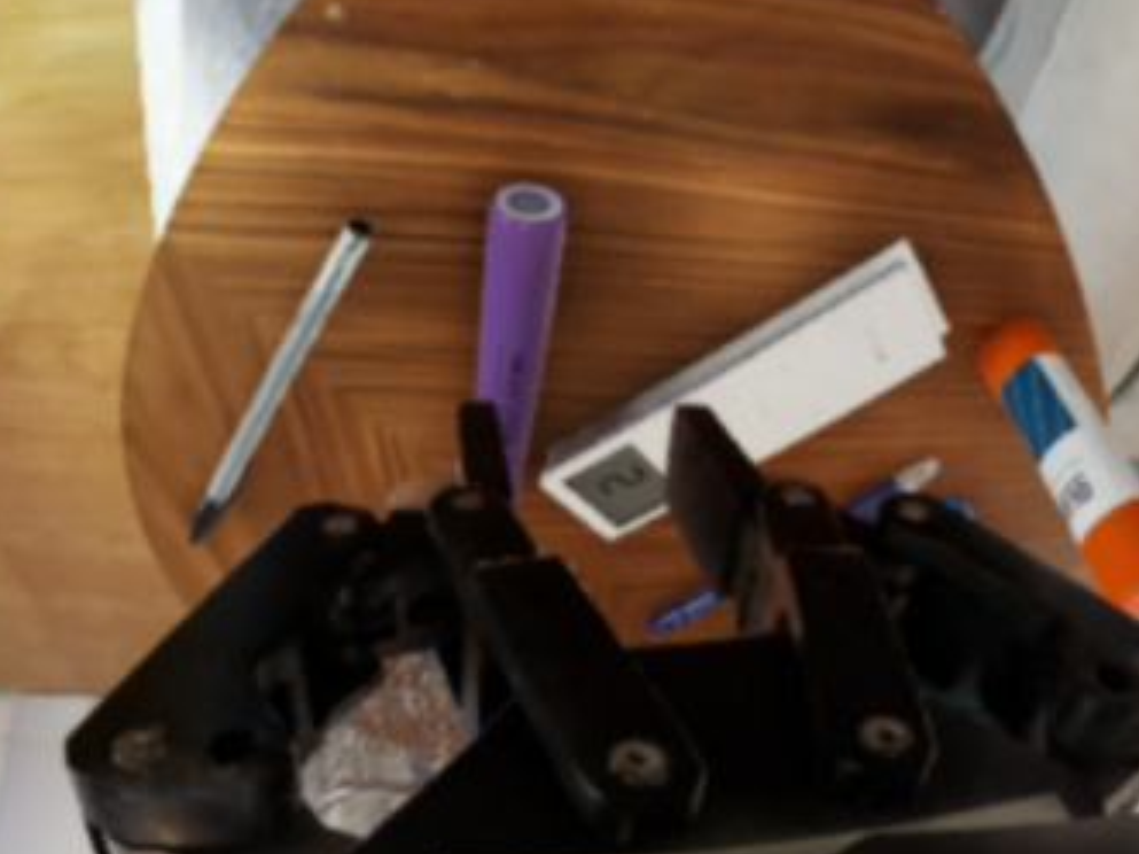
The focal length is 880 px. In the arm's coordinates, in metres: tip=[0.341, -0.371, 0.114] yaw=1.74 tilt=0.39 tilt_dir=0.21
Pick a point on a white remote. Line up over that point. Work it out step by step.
White remote: pixel (800, 377)
Going straight down, the gripper lands at: (544, 270)
Offset right in the picture: about 0.081 m
Offset up in the picture: about -0.039 m
Picture right, in the arm's axes = (cos(yaw), sin(yaw)) = (cos(1.74), sin(1.74)) = (-0.168, 0.986)
Picture up, in the arm's axes = (-sin(yaw), cos(yaw)) = (-0.986, -0.168)
Move = offset right * picture right + offset up * picture up = 0.081 * (-0.168, 0.986) + (-0.039) * (-0.986, -0.168) = (0.025, 0.086) m
Target = tip + move = (0.341, -0.371) + (0.025, 0.086) = (0.366, -0.285) m
Distance to move = sqrt(0.025^2 + 0.086^2) = 0.090 m
Lined up already (within 0.02 m)? 0.090 >= 0.02, so no
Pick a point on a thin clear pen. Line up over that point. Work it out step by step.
Thin clear pen: pixel (345, 259)
Going straight down, the gripper lands at: (544, 270)
Offset right in the picture: about -0.049 m
Offset up in the picture: about -0.004 m
Picture right, in the arm's axes = (cos(yaw), sin(yaw)) = (cos(1.74), sin(1.74)) = (-0.168, 0.986)
Picture up, in the arm's axes = (-sin(yaw), cos(yaw)) = (-0.986, -0.168)
Move = offset right * picture right + offset up * picture up = -0.049 * (-0.168, 0.986) + (-0.004) * (-0.986, -0.168) = (0.012, -0.048) m
Target = tip + move = (0.341, -0.371) + (0.012, -0.048) = (0.353, -0.419) m
Distance to move = sqrt(0.012^2 + (-0.048)^2) = 0.049 m
Lined up already (within 0.02 m)? 0.049 >= 0.02, so no
